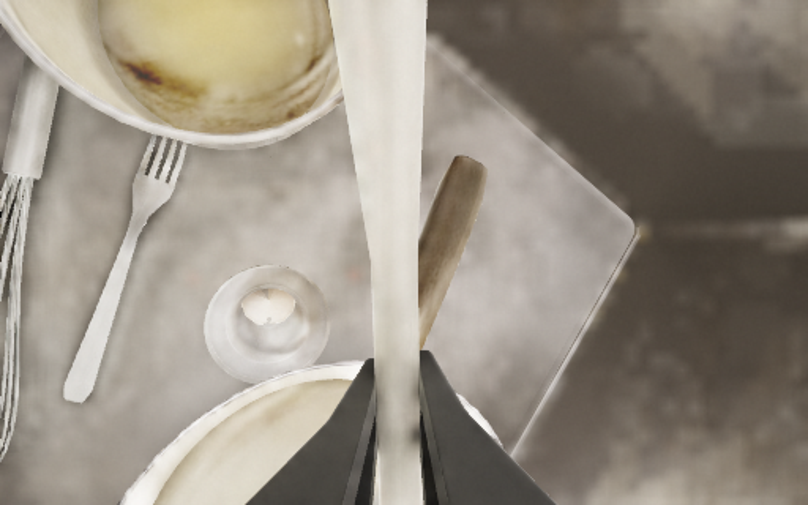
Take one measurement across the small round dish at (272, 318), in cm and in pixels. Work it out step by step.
True size ≈ 9.6 cm
Opposite edges: (205, 341), (326, 301)
Size in pixels = √((326 − 205)² + (341 − 301)²) = 127 px
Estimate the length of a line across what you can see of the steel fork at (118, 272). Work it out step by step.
True size ≈ 16.2 cm
Opposite edges: (67, 400), (156, 178)
Size in pixels = √((156 − 67)² + (400 − 178)²) = 239 px
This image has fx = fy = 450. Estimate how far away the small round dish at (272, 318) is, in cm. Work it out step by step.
Depth = focal length × true size ÷ size in pixels = 450 × 9.6 ÷ 127 = 34.0 cm
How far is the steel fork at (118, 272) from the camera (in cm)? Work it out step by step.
Depth = focal length × true size ÷ size in pixels = 450 × 16.2 ÷ 239 = 30.5 cm
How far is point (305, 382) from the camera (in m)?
0.33
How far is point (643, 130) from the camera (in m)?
0.31
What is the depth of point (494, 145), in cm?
38.5
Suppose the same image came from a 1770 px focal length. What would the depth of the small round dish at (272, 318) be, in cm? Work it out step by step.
Depth = focal length × true size ÷ size in pixels = 1770 × 9.6 ÷ 127 = 133.8 cm
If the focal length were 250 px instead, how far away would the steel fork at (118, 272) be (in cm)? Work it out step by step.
Depth = focal length × true size ÷ size in pixels = 250 × 16.2 ÷ 239 = 16.9 cm
